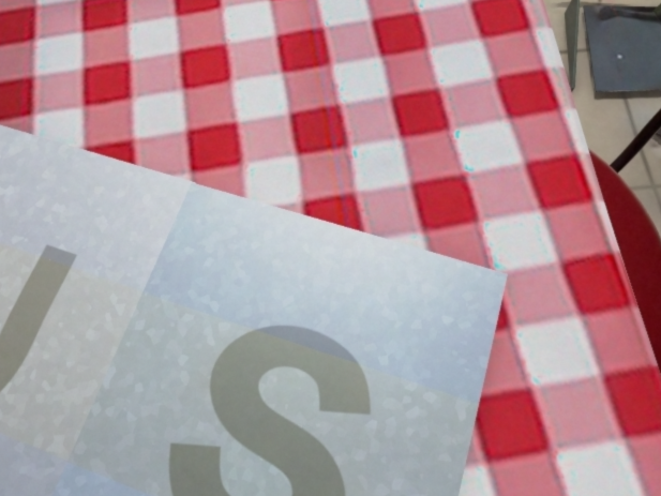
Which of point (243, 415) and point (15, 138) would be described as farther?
point (15, 138)

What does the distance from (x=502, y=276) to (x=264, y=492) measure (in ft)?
0.33

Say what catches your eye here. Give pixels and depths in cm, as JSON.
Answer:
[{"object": "grey long-handled dustpan", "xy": [655, 53], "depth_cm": 108.6}]

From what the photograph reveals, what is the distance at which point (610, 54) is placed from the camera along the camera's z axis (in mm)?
1088

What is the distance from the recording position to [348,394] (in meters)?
0.16

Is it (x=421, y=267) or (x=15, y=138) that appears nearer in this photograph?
(x=421, y=267)

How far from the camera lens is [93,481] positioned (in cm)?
15.9

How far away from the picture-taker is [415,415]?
0.16 meters

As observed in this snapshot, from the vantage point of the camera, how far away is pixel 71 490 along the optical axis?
0.521 ft

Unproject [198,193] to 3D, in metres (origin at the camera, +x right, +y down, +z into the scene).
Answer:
(-0.048, -0.020, 0.185)

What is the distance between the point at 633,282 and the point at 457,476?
14.12 inches

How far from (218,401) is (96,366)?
1.67 inches

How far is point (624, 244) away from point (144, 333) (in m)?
0.42

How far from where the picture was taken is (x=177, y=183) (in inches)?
7.35

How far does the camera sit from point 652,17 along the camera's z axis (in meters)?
1.12

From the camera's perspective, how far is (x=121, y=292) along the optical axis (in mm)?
176

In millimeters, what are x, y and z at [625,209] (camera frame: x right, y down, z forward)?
(264, -36, 458)
